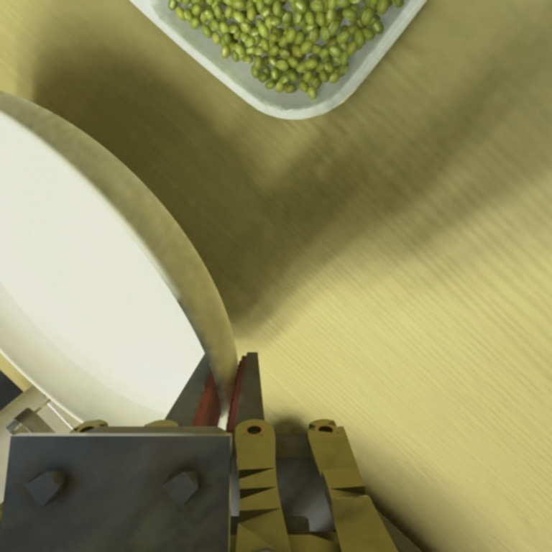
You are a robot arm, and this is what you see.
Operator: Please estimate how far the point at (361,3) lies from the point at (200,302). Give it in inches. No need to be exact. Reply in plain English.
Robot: The 3D distance between the point at (361,3) and the point at (200,302) comes to 5in.
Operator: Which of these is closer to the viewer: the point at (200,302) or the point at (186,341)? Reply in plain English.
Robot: Between the point at (200,302) and the point at (186,341), the one closer to the camera is the point at (200,302).
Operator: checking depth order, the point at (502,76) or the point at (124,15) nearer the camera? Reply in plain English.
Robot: Between the point at (502,76) and the point at (124,15), the one closer to the camera is the point at (502,76).
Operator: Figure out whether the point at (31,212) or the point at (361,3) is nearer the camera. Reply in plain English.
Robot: Looking at the point at (361,3) and the point at (31,212), the camera sits closer to the point at (361,3).
